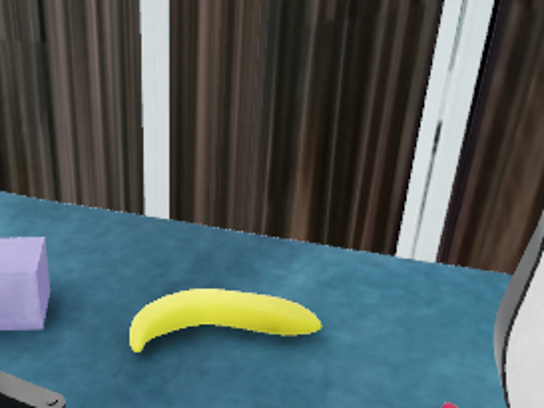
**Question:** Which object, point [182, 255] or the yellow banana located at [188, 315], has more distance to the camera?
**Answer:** point [182, 255]

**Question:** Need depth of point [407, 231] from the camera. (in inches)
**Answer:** 37.3 inches

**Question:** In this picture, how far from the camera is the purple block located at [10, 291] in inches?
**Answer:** 23.3 inches

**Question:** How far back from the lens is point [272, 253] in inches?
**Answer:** 31.2 inches

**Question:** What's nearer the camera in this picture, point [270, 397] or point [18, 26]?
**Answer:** point [270, 397]

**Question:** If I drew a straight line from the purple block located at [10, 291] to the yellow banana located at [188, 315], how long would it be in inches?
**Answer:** 6.7 inches

